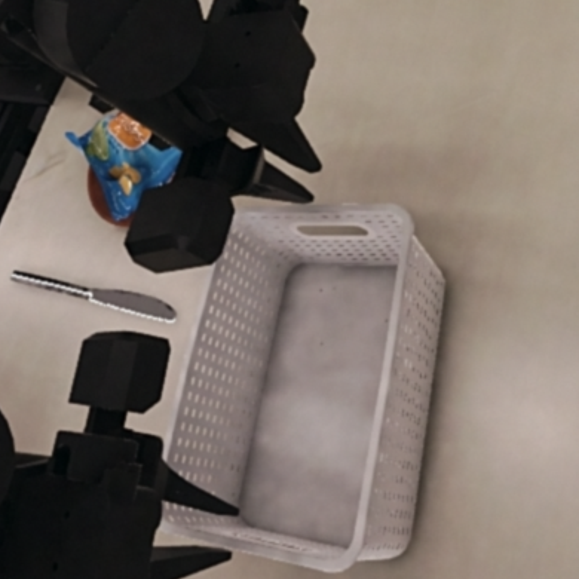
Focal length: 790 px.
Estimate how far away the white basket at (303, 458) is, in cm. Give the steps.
Physical span ≈ 16.8 cm
Opposite edges: (182, 363), (430, 397)
Apparent span = √((430 − 182)² + (397 − 363)²) = 250 px
Distance = focal length × physical span ÷ apparent span = 790 × 16.8 ÷ 250 = 53.1 cm
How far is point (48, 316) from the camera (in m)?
0.728
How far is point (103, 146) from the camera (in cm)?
72.9
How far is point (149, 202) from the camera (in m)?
0.426
